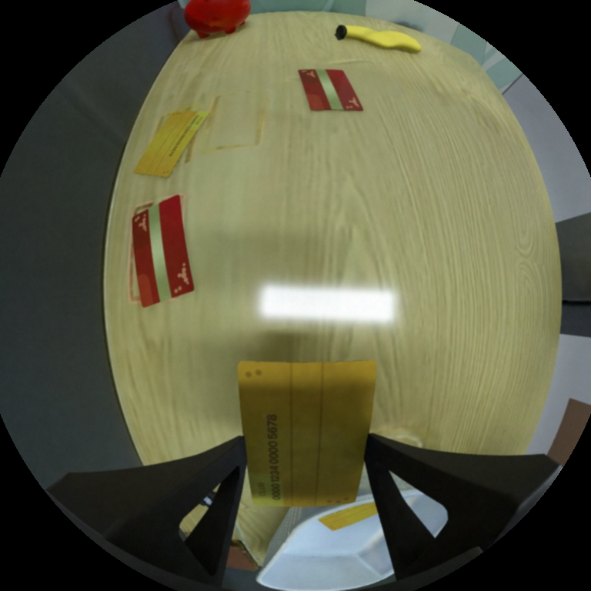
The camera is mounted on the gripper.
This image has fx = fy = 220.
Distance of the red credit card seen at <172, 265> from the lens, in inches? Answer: 6 inches from the camera.
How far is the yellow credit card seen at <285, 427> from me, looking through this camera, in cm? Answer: 8 centimetres.
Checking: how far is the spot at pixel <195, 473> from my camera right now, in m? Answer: It's about 0.04 metres away.
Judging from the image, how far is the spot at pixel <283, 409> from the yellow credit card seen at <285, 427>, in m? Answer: My estimate is 0.01 metres.
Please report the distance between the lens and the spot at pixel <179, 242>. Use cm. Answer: Estimated at 15 centimetres.
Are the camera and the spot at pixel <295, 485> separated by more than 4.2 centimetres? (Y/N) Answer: Y
